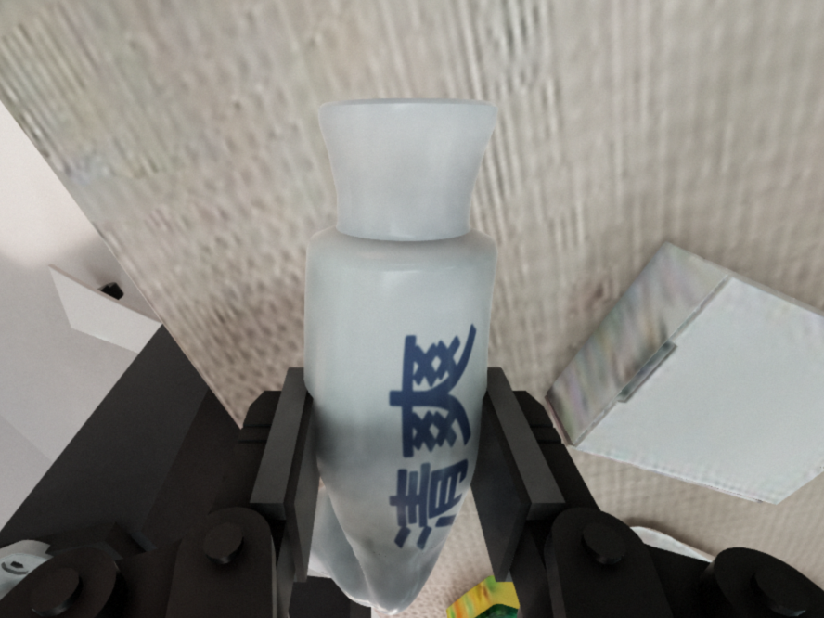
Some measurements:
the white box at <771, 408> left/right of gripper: right
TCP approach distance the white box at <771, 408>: 7.2 cm
